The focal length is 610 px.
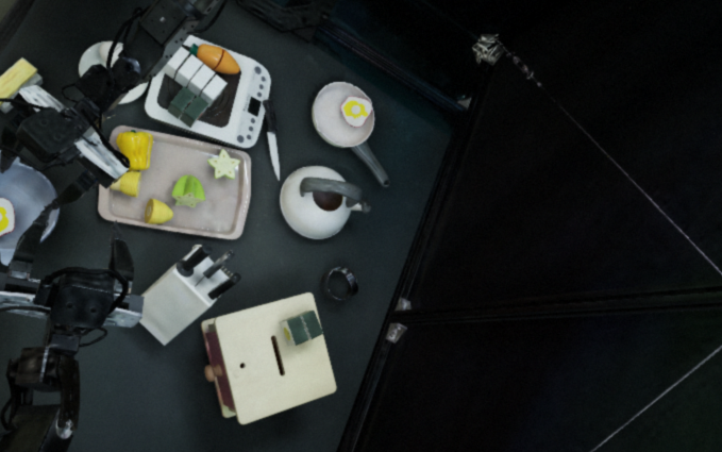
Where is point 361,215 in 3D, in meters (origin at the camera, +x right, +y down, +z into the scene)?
(0.000, -0.019, 1.083)

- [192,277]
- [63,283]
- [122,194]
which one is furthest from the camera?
[122,194]

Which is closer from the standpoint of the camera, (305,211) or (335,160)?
(305,211)

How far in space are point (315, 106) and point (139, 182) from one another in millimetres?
330

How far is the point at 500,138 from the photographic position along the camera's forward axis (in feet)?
3.49

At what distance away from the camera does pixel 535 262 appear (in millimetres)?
808

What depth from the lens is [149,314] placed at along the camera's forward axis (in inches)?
33.38

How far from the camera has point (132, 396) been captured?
2.870 feet

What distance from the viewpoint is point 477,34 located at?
1.25 metres

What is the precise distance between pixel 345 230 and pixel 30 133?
1.763 ft

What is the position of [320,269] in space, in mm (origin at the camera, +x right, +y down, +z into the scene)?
(-68, 74, 1032)

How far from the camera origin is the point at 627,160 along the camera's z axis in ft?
2.44

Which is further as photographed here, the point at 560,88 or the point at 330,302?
the point at 330,302

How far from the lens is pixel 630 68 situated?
828mm

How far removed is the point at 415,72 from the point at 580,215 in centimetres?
53.1

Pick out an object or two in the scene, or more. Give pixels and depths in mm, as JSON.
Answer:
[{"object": "toy food", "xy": [1, 211], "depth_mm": 823}, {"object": "pan", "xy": [332, 114], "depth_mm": 1087}, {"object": "sushi slice", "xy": [174, 109], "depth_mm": 909}, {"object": "wooden box", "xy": [244, 392], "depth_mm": 833}]

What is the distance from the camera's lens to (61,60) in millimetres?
913

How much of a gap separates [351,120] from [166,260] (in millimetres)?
398
